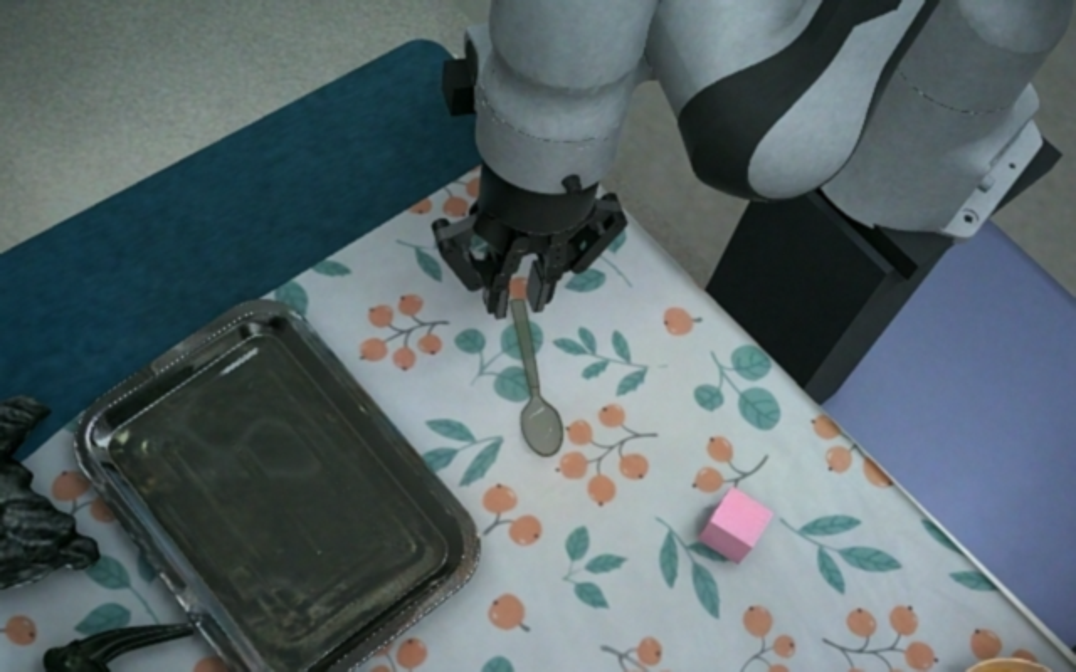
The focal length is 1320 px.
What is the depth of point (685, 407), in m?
1.002
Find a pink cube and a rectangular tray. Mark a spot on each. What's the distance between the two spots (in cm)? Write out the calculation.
Pink cube: pixel (727, 525), depth: about 91.9 cm
Rectangular tray: pixel (253, 484), depth: about 91.7 cm
Difference in the image plane: about 33.1 cm
Depth difference = 91.9 - 91.7 = 0.2 cm
Distance = sqrt(difference in the image plane^2 + depth difference^2) = sqrt(33.1^2 + 0.2^2) = 33.1 cm
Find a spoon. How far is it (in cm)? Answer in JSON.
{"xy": [540, 420], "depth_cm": 97.6}
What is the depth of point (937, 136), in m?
1.010
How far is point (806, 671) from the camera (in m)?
0.914
